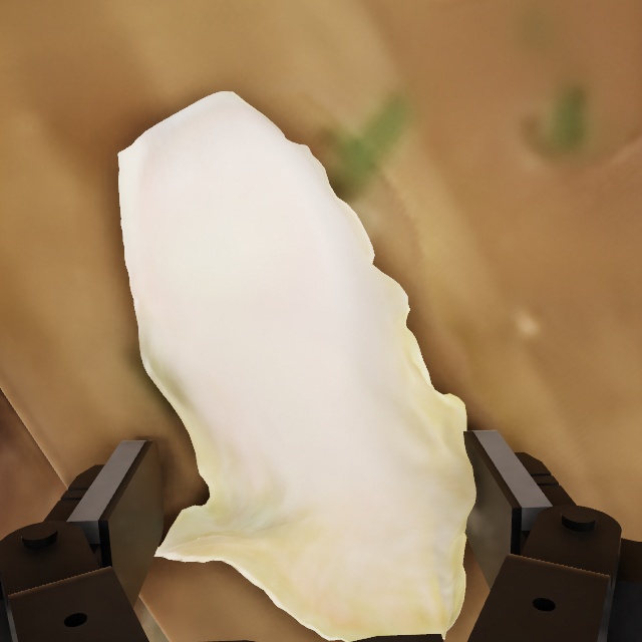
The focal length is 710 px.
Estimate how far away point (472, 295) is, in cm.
14.8
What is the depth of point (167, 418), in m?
0.153
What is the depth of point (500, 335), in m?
0.150
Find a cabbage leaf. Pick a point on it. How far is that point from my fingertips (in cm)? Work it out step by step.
Where the fingertips would meet: pixel (311, 479), depth ≈ 15.1 cm
Cabbage leaf: pixel (261, 240), depth ≈ 12.1 cm
Forward = object depth − fingertip depth = 12.1 − 15.1 = -3.0 cm
Right of the fingertips ≈ -0.8 cm
Down from the fingertips ≈ -4.7 cm
Total distance = √(forward² + right² + down²) = √((-3.0)² + (-0.8)² + (-4.7)²) = 5.6 cm
